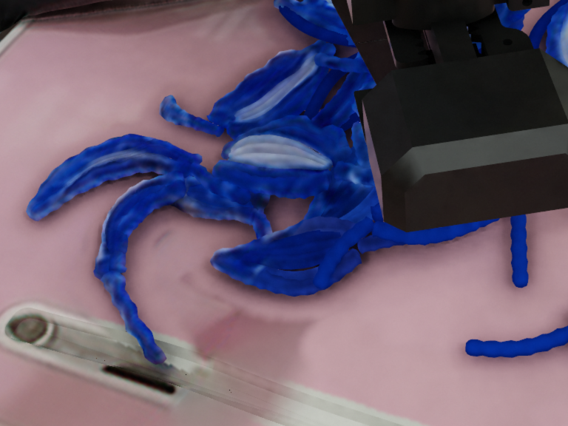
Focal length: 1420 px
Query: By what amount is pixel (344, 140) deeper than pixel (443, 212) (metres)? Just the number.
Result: 0.163
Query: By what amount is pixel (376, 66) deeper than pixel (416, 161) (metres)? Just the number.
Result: 0.119
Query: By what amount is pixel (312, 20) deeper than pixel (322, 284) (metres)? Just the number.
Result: 0.108
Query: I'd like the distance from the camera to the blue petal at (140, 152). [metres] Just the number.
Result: 0.581
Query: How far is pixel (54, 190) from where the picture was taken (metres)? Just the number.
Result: 0.575
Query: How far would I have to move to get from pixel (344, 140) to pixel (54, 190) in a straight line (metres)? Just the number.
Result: 0.119
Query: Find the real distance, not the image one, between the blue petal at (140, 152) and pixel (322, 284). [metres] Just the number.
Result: 0.108
